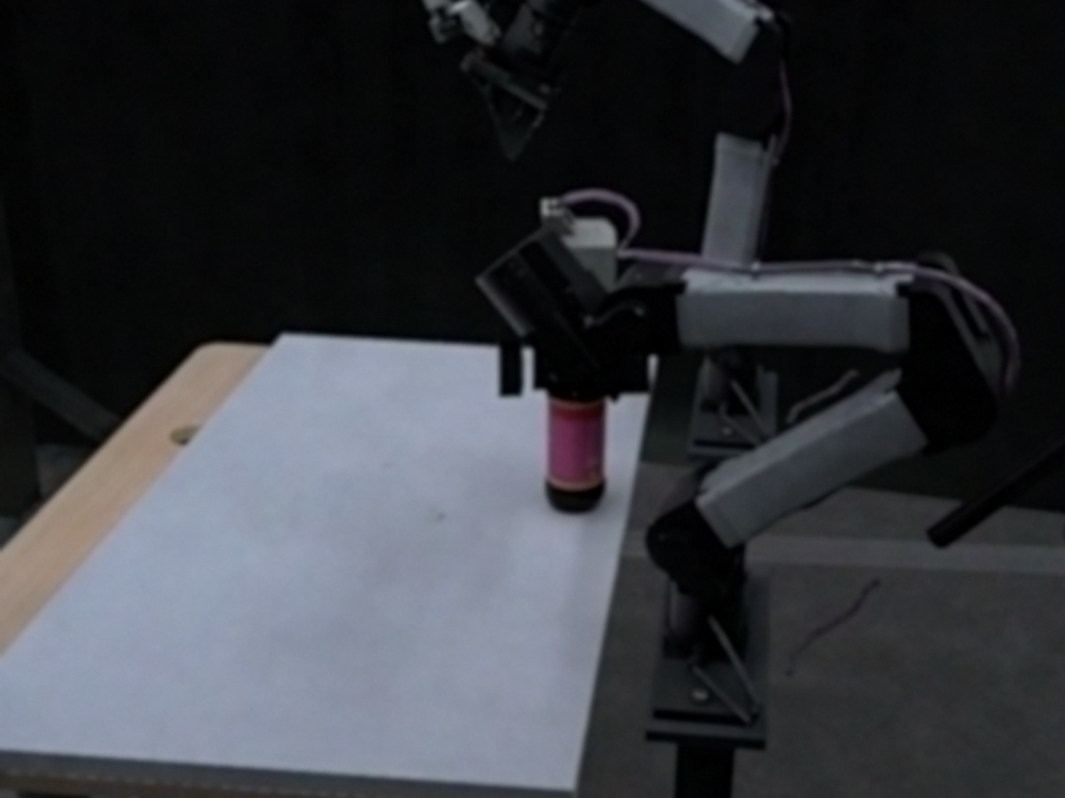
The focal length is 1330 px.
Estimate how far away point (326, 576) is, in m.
1.240
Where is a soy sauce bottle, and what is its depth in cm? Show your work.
Position in the image: (586, 446)
Edges: (547, 455), (604, 455)
Size in pixels = 604 - 547 = 57 px
True size ≈ 5.9 cm
Depth = focal length · true size / size in pixels = 1330 · 5.9 / 57 = 137.7 cm
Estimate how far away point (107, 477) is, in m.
1.428
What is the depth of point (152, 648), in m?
1.128
